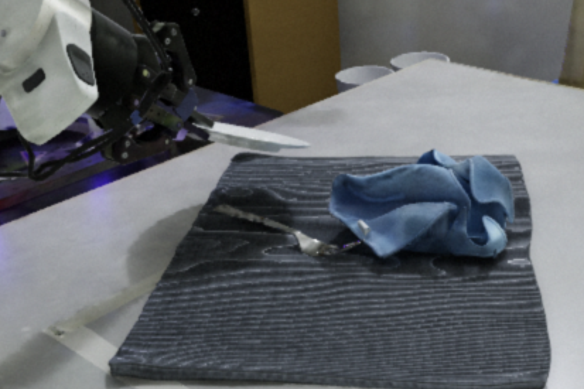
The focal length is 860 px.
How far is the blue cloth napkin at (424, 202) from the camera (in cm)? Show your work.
Real span ≈ 16.8 cm
Edges: (329, 204), (513, 202)
Span in pixels = √((513 - 329)² + (204 - 202)²) = 184 px
Depth = focal length × real span / span in pixels = 860 × 16.8 / 184 = 78.5 cm
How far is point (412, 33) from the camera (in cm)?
239.7
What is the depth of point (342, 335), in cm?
67.4
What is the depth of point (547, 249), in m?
0.772
